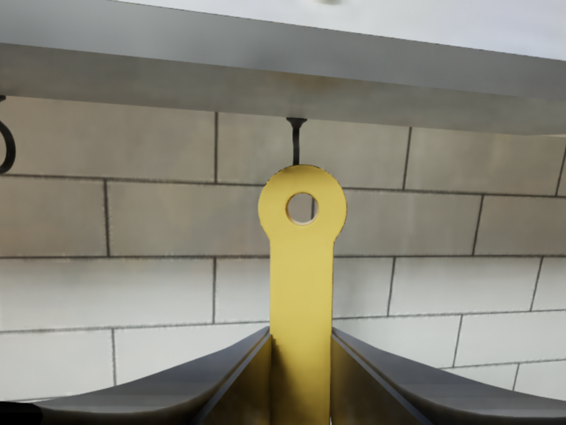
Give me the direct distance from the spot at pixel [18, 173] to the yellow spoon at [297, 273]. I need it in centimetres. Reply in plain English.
Roughly 14.0 cm in a straight line.

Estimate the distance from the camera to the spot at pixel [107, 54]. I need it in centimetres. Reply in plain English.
Roughly 4.9 cm.

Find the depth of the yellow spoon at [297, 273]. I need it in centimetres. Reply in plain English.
About 8.1 cm.

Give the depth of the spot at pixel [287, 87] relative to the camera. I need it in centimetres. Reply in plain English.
Close to 6.7 cm.

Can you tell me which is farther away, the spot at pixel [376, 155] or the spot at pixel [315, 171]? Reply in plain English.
Looks like the spot at pixel [376, 155].

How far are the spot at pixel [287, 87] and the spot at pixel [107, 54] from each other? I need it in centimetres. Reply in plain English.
About 3.2 cm, straight-line.

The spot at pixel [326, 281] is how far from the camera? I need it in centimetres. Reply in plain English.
Maybe 8.1 cm.

